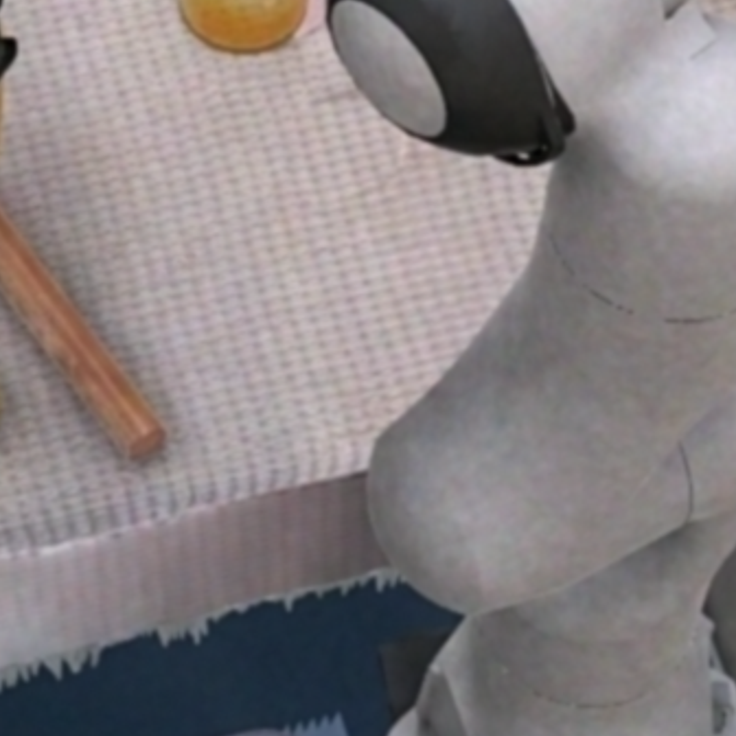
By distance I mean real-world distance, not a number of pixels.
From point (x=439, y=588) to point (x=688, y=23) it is 0.34 meters.
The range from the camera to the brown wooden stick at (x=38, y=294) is 2.65 meters.
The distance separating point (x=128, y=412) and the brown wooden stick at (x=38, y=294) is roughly 0.09 meters.
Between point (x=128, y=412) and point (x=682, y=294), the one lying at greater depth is point (x=128, y=412).
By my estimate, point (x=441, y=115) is 1.97 meters from the camera.
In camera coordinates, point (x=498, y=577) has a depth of 2.21 meters.
